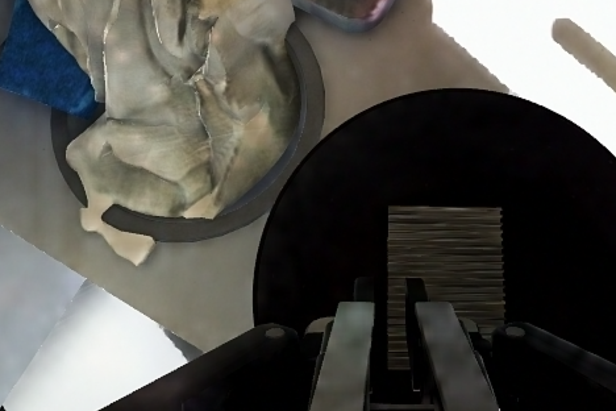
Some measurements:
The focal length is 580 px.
Question: Distance of the blue sponge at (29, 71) from the lens?
A) 69.8 centimeters
B) 33.7 centimeters
C) 144.5 centimeters
Answer: B)

Question: The gripper should point straight at the beige cloth at (127, 16). How far must it move in each in-plane direction?
A) left: 13.0 centimeters, then up: 10.5 centimeters
B) left: 13.0 centimeters, then down: 10.5 centimeters
C) right: 13.0 centimeters, then down: 10.5 centimeters
D) right: 13.0 centimeters, then up: 10.5 centimeters
Answer: A)

Question: does the gripper need to shift left to line up with the blue sponge
A) Yes
B) No
Answer: A)

Question: My hand camera: how far up or down to the blue sponge from my aim?
A) down: 7.7 centimeters
B) up: 7.7 centimeters
Answer: B)

Question: Is the gripper to the left of pixel (610, 103) in the image?
A) Yes
B) No
Answer: A)

Question: Find the gripper-frame vertical offset from the pointing axis to pixel (610, 103).
A) up: 5.8 centimeters
B) down: 5.8 centimeters
Answer: A)

